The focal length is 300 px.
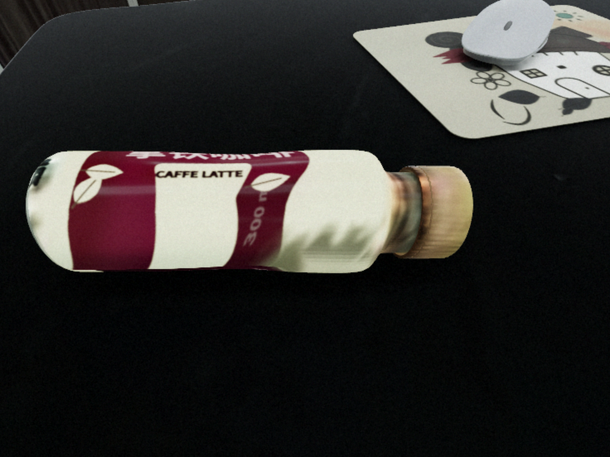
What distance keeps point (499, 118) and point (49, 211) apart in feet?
0.929

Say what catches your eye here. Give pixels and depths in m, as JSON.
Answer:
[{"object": "white mouse", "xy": [496, 42], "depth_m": 0.294}, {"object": "latte bottle", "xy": [107, 223], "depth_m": 0.103}]

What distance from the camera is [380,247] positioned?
12.1 centimetres

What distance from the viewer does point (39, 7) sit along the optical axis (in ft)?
1.858

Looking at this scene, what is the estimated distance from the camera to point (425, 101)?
0.260 meters

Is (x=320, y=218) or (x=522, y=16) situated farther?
(x=522, y=16)

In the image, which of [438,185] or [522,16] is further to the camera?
[522,16]

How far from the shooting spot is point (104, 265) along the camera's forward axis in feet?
0.374

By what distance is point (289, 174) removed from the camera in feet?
0.375

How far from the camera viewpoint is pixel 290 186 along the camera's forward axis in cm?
11.2

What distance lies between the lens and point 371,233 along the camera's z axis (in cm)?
11.5

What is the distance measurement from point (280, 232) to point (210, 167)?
0.123 feet

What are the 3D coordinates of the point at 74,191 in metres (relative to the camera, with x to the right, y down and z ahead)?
(-0.088, -0.014, 0.102)

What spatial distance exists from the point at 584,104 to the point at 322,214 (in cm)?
26.1

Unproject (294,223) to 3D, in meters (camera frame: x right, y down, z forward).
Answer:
(-0.005, -0.002, 0.111)

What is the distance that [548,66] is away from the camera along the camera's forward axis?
30.7 cm

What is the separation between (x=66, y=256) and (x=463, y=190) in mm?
159

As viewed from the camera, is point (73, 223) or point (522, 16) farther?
point (522, 16)
